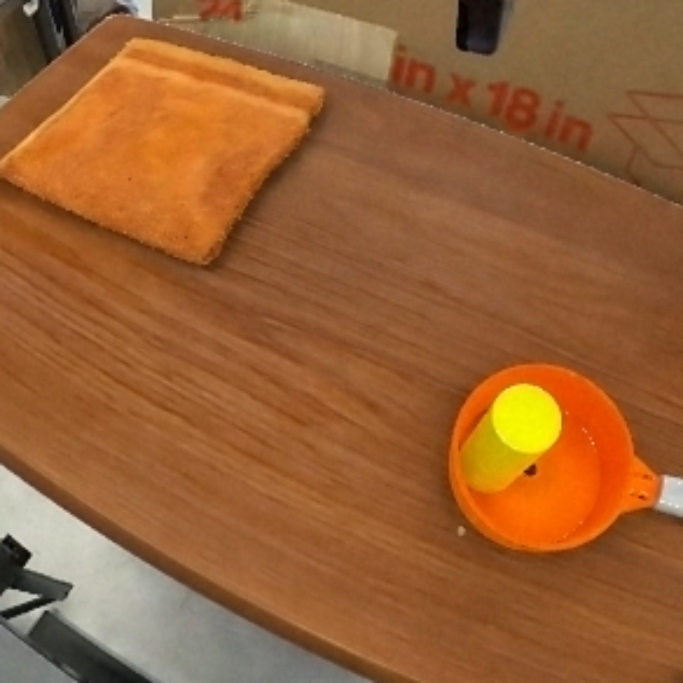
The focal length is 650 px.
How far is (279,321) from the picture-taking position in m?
0.341

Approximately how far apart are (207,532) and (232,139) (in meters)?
0.245

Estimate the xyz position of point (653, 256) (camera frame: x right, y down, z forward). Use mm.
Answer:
(201, -49, 379)

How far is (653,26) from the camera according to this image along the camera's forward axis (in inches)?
13.96

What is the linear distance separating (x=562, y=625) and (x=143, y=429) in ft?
0.723

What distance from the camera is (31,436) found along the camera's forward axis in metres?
0.297

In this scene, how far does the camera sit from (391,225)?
37.7 centimetres

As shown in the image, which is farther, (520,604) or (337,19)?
(337,19)

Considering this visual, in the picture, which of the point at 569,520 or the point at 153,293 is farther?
the point at 153,293

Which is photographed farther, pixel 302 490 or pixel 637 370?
pixel 637 370

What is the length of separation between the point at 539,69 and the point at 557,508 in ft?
0.970

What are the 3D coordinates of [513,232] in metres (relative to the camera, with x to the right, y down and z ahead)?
(0.105, -0.064, 0.381)

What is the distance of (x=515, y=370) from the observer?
0.299m

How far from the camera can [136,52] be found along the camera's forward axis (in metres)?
0.436

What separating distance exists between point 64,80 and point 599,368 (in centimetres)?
42.2

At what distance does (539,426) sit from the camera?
9.75 inches

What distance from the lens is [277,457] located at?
304mm

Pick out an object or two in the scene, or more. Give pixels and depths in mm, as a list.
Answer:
- orange pan (597, 447): 307 mm
- orange folded towel (174, 106): 407 mm
